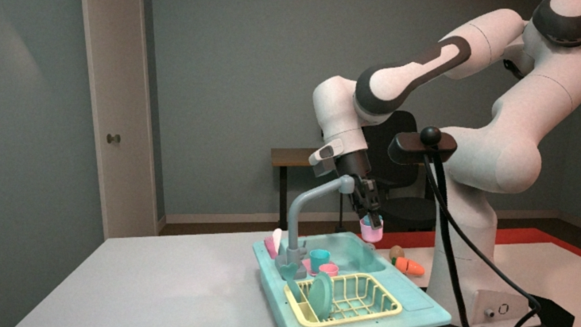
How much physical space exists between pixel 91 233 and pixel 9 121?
84.9 centimetres

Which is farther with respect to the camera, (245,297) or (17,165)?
(17,165)

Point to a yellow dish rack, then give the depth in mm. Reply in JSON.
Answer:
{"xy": [304, 313], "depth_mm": 618}

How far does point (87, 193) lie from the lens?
1969 millimetres

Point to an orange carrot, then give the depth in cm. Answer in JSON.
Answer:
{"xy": [415, 268], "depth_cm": 93.0}

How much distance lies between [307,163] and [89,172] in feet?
4.679

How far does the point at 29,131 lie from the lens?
1484mm

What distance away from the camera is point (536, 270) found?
3.217 feet

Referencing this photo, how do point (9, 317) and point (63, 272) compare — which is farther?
point (63, 272)

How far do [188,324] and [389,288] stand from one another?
412 mm

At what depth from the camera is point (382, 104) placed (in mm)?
700

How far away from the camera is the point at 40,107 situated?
1.564m

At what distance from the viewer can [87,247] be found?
196.4 centimetres

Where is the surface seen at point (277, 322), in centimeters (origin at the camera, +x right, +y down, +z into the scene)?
(-2.6, 32.0, 72.1)

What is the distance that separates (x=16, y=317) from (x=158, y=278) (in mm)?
933

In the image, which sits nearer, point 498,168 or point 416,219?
point 498,168

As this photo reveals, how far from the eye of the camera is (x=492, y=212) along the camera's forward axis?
706 mm

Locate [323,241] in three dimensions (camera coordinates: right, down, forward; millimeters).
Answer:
(86, 200, 922)

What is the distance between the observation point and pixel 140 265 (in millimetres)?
990

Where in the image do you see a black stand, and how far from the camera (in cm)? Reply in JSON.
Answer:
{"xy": [439, 142], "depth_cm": 38.8}
